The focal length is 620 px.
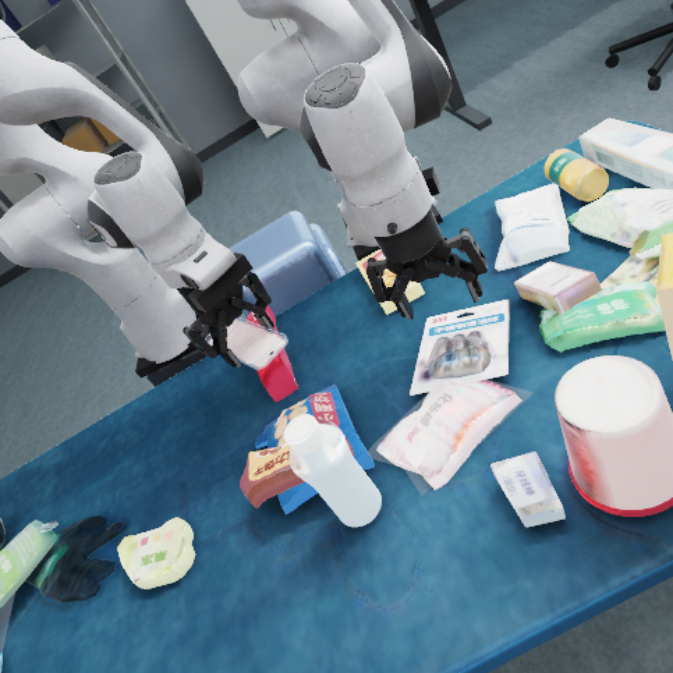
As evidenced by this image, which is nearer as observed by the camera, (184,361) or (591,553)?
(591,553)

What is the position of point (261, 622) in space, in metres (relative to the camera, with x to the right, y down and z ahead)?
(-0.087, 0.327, 0.718)

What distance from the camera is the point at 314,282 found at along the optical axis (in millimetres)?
1303

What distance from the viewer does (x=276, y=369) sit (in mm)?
974

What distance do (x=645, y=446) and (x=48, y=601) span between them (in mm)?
829

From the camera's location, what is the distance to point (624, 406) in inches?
22.03

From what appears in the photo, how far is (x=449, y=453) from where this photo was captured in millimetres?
745

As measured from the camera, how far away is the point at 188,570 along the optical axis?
823mm

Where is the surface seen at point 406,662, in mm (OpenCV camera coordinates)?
(67, 316, 614)

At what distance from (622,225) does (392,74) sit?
1.312ft

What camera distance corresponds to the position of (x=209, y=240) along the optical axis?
82.7 cm

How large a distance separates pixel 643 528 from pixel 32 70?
2.943 feet

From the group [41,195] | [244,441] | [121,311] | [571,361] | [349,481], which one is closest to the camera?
[349,481]

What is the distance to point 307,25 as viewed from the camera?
0.92 metres

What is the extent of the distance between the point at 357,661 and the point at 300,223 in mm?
916

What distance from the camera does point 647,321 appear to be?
2.428 ft

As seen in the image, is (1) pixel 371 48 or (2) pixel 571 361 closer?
(2) pixel 571 361
